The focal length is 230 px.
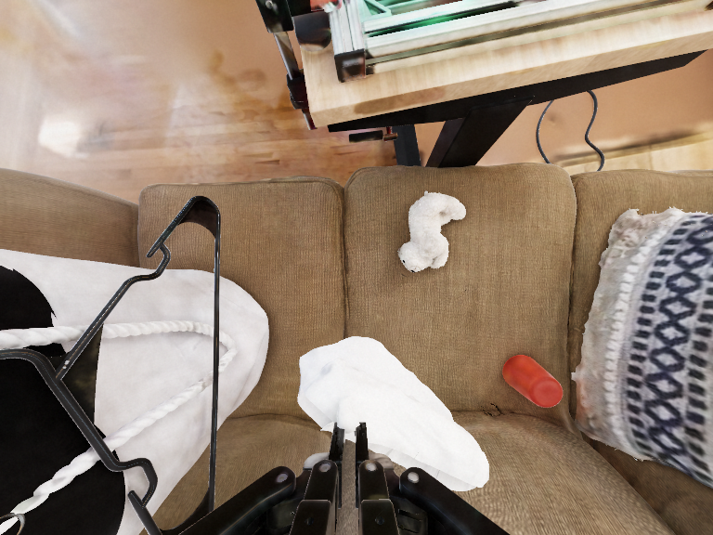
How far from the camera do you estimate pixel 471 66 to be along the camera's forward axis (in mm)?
309

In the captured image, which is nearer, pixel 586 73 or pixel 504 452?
pixel 586 73

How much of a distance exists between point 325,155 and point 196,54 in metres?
0.880

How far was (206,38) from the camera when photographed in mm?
1181

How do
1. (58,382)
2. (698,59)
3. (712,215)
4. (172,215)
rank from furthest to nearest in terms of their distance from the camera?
(698,59) → (172,215) → (712,215) → (58,382)

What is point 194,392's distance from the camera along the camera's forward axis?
290 millimetres

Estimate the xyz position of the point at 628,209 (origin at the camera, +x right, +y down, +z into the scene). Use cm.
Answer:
(60.0, -12.8, 51.1)

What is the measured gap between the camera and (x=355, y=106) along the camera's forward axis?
32.2 cm

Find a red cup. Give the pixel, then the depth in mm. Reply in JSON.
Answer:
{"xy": [533, 380], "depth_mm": 446}

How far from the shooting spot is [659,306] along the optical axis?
395 mm

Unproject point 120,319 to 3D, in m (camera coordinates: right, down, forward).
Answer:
(-0.287, 0.064, 0.281)

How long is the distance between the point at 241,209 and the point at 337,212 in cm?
23.6

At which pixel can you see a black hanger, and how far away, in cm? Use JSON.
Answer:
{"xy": [68, 386], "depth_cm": 18.5}

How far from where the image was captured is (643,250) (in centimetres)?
43.5

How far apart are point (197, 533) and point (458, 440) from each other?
211 mm

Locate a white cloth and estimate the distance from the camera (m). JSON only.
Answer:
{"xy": [348, 399], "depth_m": 0.155}

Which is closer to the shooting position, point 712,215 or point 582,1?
point 582,1

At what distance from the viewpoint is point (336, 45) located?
284mm

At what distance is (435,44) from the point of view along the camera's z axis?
11.37 inches

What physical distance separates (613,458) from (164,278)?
3.018ft

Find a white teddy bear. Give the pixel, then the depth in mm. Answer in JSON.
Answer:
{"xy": [427, 208], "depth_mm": 462}
